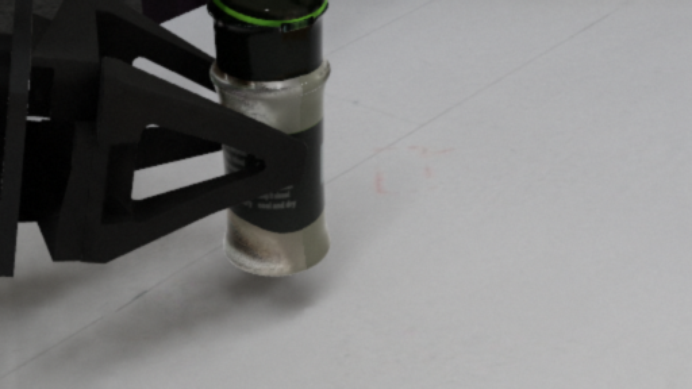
Question: How far into the scene is the point at (77, 85), counting from the camera?
Answer: 0.436 metres

Question: Work out how far the point at (242, 45) is from the camera's viewpoint.
Answer: 0.453 metres

Question: Is the gap between the camera and the point at (150, 97) smaller than 0.29 metres?
Answer: No

Question: Checking: how far is the point at (129, 191) from my camera right now?
Answer: 0.451 metres

Question: Please determine how far apart the point at (242, 45) and the point at (77, 85) are.
Answer: 0.056 metres

